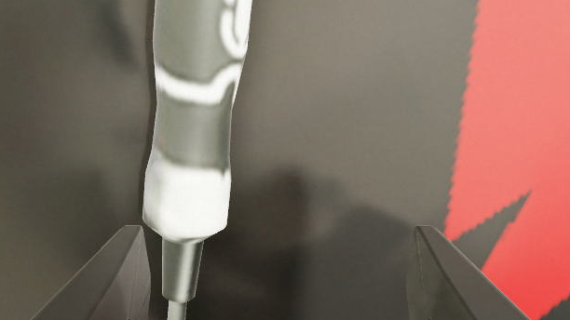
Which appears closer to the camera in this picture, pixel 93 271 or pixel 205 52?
pixel 93 271

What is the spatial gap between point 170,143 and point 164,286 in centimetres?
3.7

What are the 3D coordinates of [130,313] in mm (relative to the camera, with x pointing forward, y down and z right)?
(98, 23, -23)

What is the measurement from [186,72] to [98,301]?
0.066 metres

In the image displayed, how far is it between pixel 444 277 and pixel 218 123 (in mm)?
70

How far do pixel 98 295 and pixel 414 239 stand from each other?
5.1cm

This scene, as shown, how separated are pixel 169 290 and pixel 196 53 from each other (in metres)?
0.058

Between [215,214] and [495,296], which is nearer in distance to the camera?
[495,296]

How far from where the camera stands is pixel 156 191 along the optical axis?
5.74 inches

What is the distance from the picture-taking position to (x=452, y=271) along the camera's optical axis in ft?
0.297

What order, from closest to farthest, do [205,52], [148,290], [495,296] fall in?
[495,296] → [148,290] → [205,52]

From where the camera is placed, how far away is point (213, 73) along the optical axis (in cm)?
13.8

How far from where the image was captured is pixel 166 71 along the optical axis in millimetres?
139

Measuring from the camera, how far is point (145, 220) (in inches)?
5.92

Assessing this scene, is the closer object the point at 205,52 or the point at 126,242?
the point at 126,242

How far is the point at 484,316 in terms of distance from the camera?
0.079 metres

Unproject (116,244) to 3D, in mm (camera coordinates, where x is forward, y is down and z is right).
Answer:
(98, 13, -25)

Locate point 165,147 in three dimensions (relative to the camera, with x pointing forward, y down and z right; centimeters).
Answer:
(14.4, -0.3, -2.6)

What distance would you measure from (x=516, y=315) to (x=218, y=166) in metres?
0.081

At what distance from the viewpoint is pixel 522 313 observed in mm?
80

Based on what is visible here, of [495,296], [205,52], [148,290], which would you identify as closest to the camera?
[495,296]

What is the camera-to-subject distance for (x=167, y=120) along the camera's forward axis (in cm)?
14.3

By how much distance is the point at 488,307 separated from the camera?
81 mm
